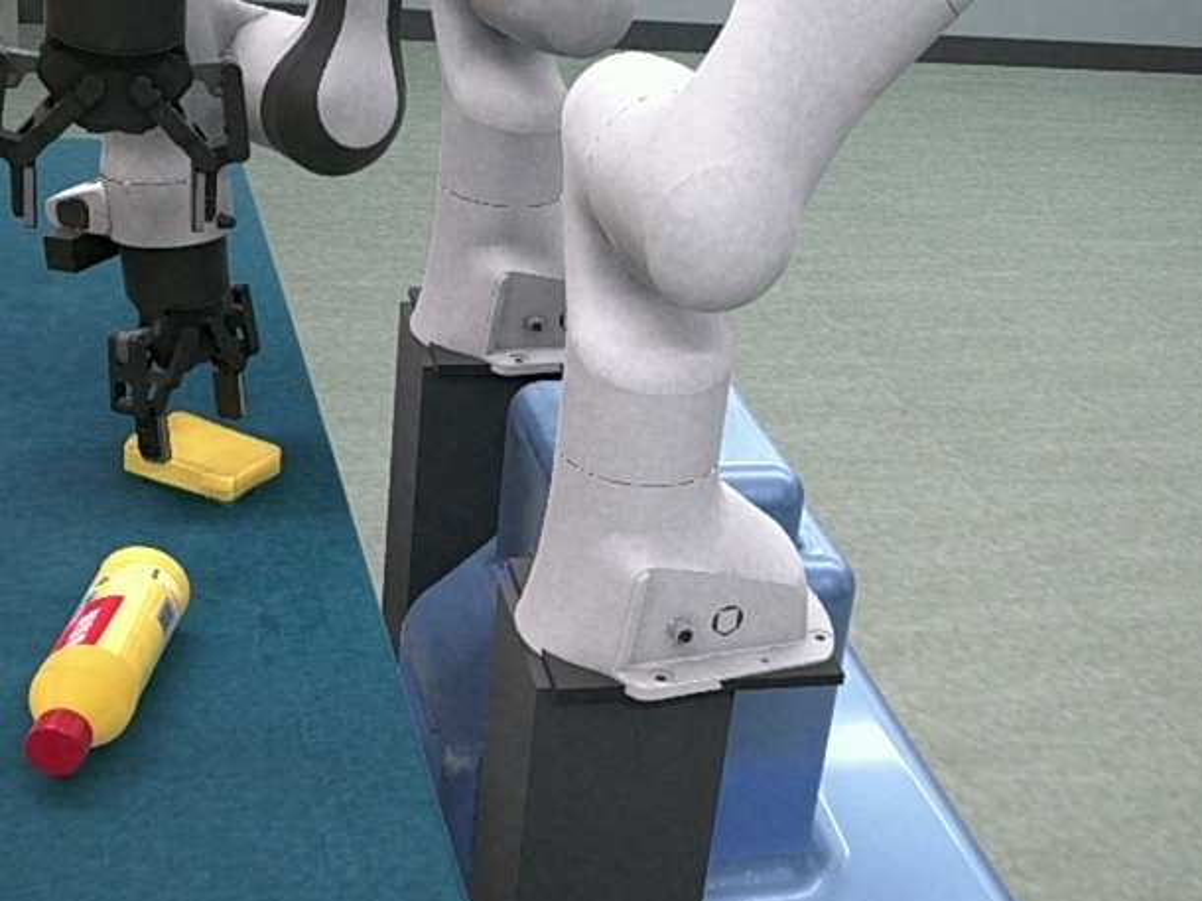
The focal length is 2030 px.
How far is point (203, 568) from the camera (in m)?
1.419
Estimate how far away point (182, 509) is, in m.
1.487
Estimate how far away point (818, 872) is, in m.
1.768
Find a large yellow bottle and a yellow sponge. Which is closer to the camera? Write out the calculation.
Large yellow bottle: pixel (121, 659), depth ≈ 121.7 cm
Yellow sponge: pixel (217, 452), depth ≈ 151.7 cm
Depths: 121.7 < 151.7
Answer: large yellow bottle
